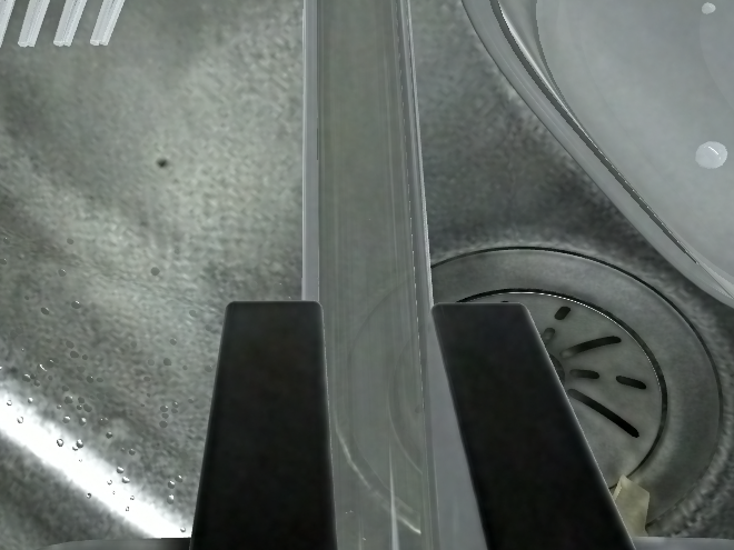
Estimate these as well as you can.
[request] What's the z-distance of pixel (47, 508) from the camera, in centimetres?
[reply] 35.6
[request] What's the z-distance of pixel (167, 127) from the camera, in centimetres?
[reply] 30.7
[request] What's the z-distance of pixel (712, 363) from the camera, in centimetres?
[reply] 32.4
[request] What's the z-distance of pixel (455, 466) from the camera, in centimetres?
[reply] 6.6
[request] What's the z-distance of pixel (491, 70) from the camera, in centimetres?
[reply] 28.5
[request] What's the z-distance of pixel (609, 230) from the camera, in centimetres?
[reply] 30.3
